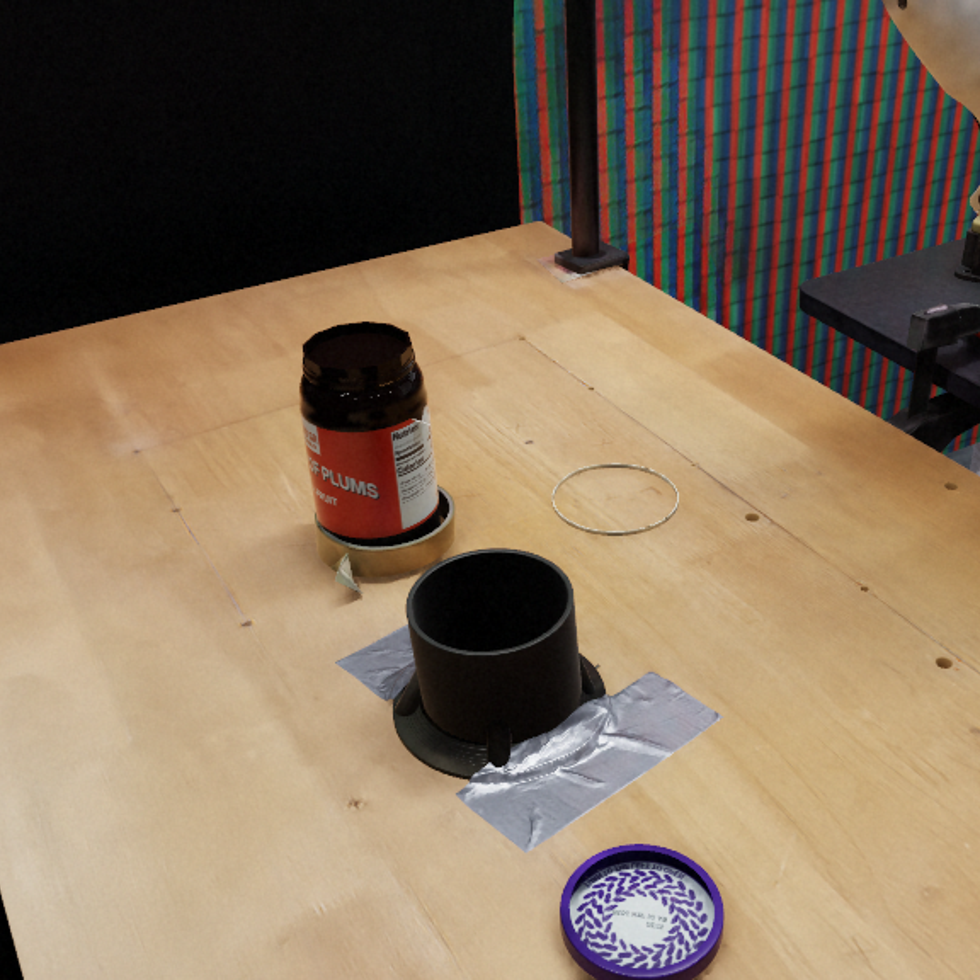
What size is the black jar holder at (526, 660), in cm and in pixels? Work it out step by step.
Real size ≈ 9.7 cm
Opposite edges: (449, 558), (514, 746)
Apparent size = √((514 - 449)² + (746 - 558)²) = 199 px
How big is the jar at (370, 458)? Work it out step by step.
Real size ≈ 12.7 cm
Opposite edges: (355, 323), (380, 547)
Apparent size = √((380 - 355)² + (547 - 323)²) = 225 px
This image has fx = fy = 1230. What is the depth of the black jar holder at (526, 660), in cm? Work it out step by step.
Depth = focal length × real size / apparent size = 1230 × 9.7 / 199 = 60.0 cm
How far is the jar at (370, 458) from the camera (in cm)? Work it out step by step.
Depth = focal length × real size / apparent size = 1230 × 12.7 / 225 = 69.4 cm
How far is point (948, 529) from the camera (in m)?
0.73
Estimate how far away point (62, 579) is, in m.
0.71
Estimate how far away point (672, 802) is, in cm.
55.3
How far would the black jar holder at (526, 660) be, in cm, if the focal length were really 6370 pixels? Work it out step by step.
Depth = focal length × real size / apparent size = 6370 × 9.7 / 199 = 310.5 cm
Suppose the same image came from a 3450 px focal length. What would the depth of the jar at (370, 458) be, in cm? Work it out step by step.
Depth = focal length × real size / apparent size = 3450 × 12.7 / 225 = 194.7 cm
